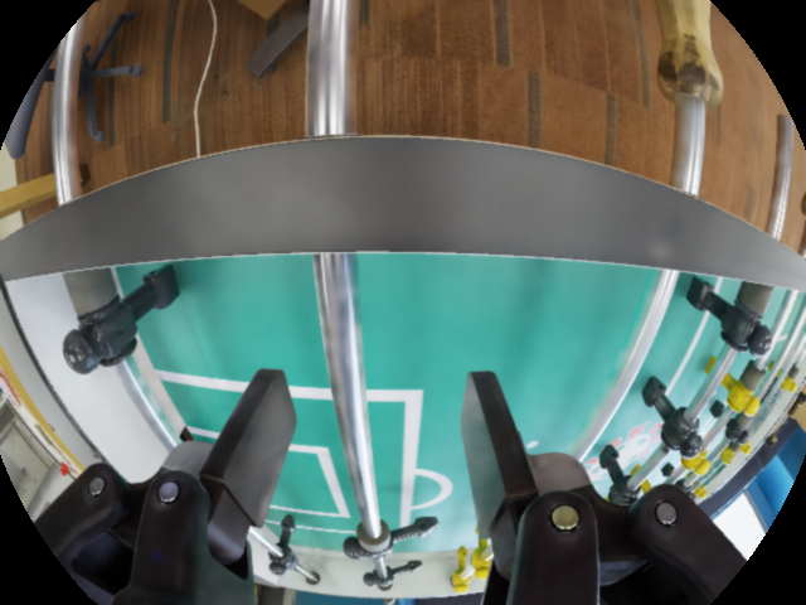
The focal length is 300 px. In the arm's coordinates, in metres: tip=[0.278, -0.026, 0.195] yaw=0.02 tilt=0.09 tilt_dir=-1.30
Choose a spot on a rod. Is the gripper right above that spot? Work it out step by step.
Rod: at (689, 178)
Spot straight below the gripper: (386, 256)
Offset right in the image ≈ 0.130 m
Offset up in the image ≈ 0.071 m
Image right, in the arm's axes = (cos(yaw), sin(yaw)) = (cos(0.02), sin(0.02)) = (1.000, 0.020)
Image up, in the arm's axes = (-sin(yaw), cos(yaw)) = (-0.020, 1.000)
Move = offset right × image right + offset up × image up = 0.130 × (1.000, 0.020) + 0.071 × (-0.020, 1.000) = (0.129, 0.074) m
Target = tip + move = (0.278, -0.026) + (0.129, 0.074) = (0.407, 0.048) m
Distance to move = √(0.129² + 0.074²) = 0.149 m
Lined up (within 0.02 m)? 0.149 ≥ 0.02, so no
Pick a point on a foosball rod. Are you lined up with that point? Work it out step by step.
Foosball rod: at (675, 426)
Spot straight below the gripper: (386, 256)
Offset right in the image ≈ 0.266 m
Offset up in the image ≈ -0.126 m
Image right, in the arm's axes = (cos(yaw), sin(yaw)) = (cos(0.02), sin(0.02)) = (1.000, 0.020)
Image up, in the arm's axes = (-sin(yaw), cos(yaw)) = (-0.020, 1.000)
Move = offset right × image right + offset up × image up = 0.266 × (1.000, 0.020) + (-0.126) × (-0.020, 1.000) = (0.269, -0.121) m
Target = tip + move = (0.278, -0.026) + (0.269, -0.121) = (0.547, -0.147) m
Distance to move = √(0.269² + (-0.121)²) = 0.295 m
Lined up (within 0.02 m)? 0.295 ≥ 0.02, so no
